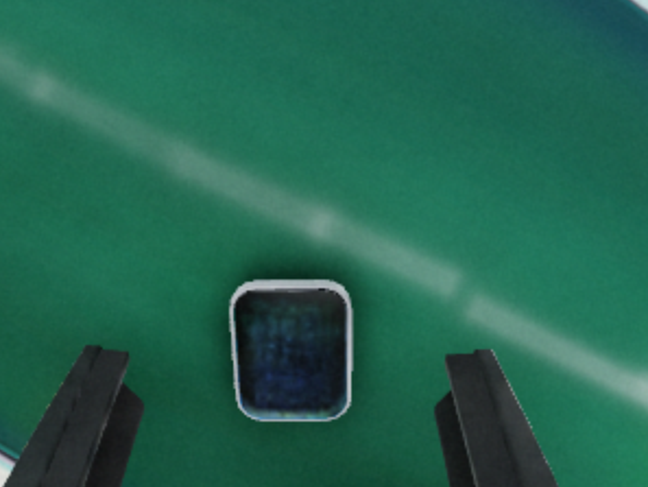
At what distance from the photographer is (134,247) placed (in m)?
0.166

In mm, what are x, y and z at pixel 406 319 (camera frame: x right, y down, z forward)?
(27, 25, 173)

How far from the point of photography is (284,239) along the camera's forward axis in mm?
166

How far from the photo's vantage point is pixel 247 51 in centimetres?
15.3

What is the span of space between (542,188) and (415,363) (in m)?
0.072

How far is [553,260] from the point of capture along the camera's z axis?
0.557 feet

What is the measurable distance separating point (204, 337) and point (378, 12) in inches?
4.67

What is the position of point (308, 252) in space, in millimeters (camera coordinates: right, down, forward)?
(-5, 3, 167)

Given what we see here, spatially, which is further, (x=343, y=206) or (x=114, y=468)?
(x=343, y=206)

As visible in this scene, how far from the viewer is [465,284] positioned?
17.1cm

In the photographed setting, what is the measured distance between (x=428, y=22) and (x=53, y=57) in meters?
0.122

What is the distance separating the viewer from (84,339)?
0.173 metres

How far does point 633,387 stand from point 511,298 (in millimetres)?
72

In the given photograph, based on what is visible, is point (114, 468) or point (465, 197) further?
point (465, 197)

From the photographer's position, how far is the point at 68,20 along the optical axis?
149mm

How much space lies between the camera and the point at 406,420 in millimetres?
182

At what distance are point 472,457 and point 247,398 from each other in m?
0.086

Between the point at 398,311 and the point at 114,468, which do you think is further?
the point at 398,311

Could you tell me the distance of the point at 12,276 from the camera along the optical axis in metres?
0.168

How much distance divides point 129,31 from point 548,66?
13.5cm

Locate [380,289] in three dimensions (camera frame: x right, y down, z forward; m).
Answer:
(0.018, 0.015, 0.171)
